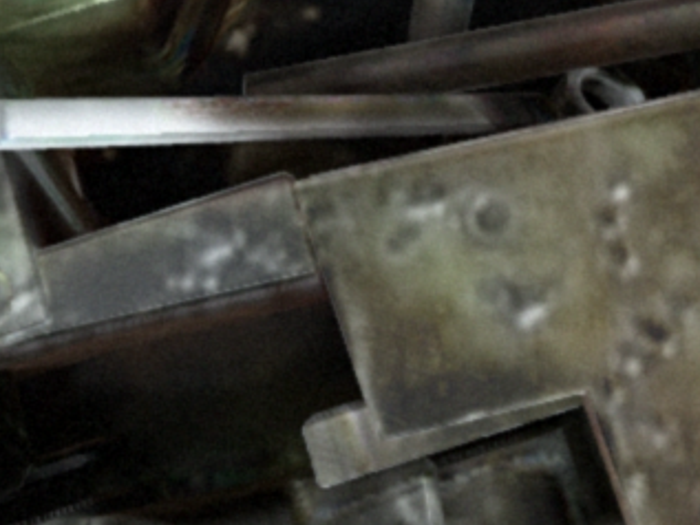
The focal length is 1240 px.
the surface at (297,349) camera distance: 15.2 in.
the surface at (497,464) depth estimate: 11.9 in.
sensor-to-surface at (118,393) distance: 15.1 in.
range the surface at (497,464) to the surface at (409,159): 3.0 in.
lens-to-surface at (409,159) distance: 11.1 in.
the surface at (131,256) depth value: 11.1 in.
sensor-to-surface at (277,76) distance: 13.8 in.
